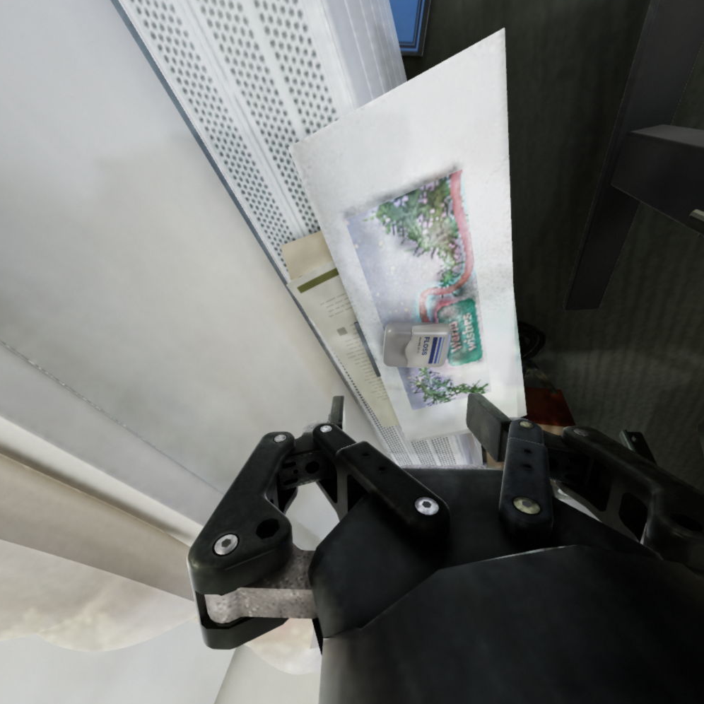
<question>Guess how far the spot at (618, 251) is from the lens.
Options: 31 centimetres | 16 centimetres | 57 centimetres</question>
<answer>57 centimetres</answer>
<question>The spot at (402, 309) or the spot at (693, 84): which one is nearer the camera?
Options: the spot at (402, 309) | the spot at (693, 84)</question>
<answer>the spot at (402, 309)</answer>
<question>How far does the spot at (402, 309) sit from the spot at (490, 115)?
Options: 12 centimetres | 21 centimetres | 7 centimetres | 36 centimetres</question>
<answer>12 centimetres</answer>
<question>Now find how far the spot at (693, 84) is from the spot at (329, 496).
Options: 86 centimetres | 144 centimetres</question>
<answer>86 centimetres</answer>
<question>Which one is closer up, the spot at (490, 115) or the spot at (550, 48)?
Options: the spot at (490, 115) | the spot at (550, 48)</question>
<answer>the spot at (490, 115)</answer>
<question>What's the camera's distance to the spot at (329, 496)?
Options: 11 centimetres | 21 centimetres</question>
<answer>11 centimetres</answer>
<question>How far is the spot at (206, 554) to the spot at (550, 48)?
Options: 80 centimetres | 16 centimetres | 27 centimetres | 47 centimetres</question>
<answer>80 centimetres</answer>
